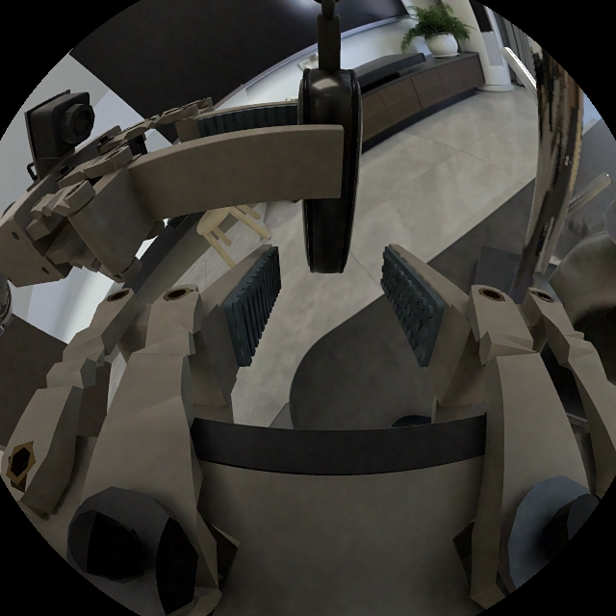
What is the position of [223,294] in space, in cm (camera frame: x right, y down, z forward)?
(-2.0, -0.3, 5.4)

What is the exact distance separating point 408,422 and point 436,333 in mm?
157

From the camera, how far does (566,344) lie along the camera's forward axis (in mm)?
23

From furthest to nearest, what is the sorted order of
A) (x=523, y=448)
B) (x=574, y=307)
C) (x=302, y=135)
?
(x=574, y=307) → (x=302, y=135) → (x=523, y=448)

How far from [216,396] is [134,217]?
0.177 ft

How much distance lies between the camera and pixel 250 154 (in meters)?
0.049

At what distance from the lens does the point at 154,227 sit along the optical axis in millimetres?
64

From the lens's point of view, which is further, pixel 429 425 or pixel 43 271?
pixel 43 271

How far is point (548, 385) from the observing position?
17 mm

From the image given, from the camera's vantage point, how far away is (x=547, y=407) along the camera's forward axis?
0.014 meters

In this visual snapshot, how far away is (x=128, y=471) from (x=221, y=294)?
45mm

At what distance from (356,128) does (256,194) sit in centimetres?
3.2

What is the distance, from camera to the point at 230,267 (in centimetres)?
134.3

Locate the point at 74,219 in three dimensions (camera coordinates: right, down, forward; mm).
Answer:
(-54, -21, 35)

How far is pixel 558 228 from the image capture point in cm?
6.1

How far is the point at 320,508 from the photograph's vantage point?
0.58 inches

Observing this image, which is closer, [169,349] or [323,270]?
[169,349]
